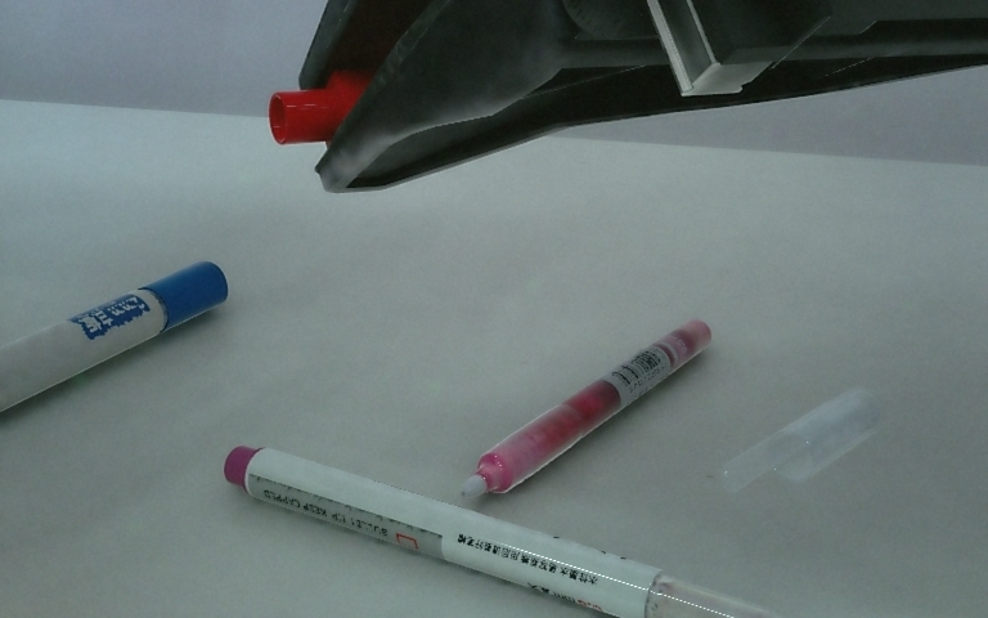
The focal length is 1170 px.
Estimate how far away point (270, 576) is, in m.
0.23
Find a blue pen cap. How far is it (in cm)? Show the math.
Pixel: (182, 285)
Edges: (176, 271), (197, 315)
Size in the image = sqrt((197 - 176)^2 + (315 - 271)^2) = 49 px
Actual size ≈ 1.5 cm
Distance from the camera = focal length * actual size / size in the image = 1170 * 1.5 / 49 = 35.8 cm
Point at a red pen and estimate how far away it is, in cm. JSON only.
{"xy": [525, 444], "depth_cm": 26.3}
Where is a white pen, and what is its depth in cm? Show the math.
Pixel: (557, 565)
Edges: (492, 575), (509, 522)
Size in the image = sqrt((509 - 492)^2 + (575 - 522)^2) = 56 px
Actual size ≈ 1.0 cm
Distance from the camera = focal length * actual size / size in the image = 1170 * 1.0 / 56 = 20.9 cm
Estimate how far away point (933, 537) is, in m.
0.24
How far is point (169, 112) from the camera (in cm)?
78.9
